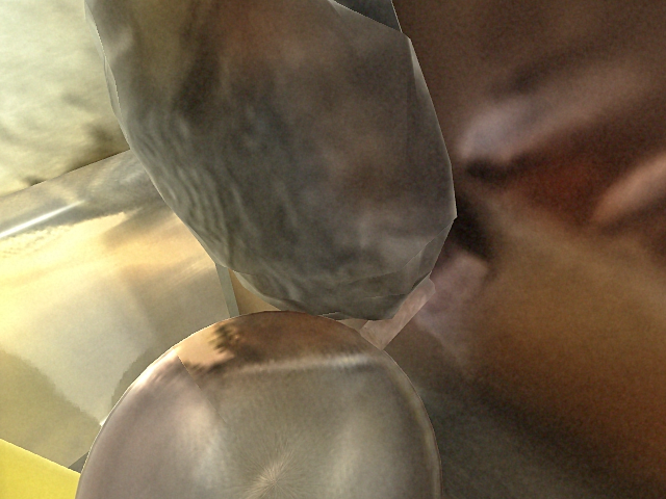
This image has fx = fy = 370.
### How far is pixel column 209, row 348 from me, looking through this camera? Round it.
13 cm.

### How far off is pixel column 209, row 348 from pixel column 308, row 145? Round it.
8 cm.

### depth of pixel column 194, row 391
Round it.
12 cm.

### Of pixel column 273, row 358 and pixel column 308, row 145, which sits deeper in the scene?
Pixel column 273, row 358.

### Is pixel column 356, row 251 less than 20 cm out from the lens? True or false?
True.

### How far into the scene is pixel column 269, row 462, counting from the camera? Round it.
12 cm.

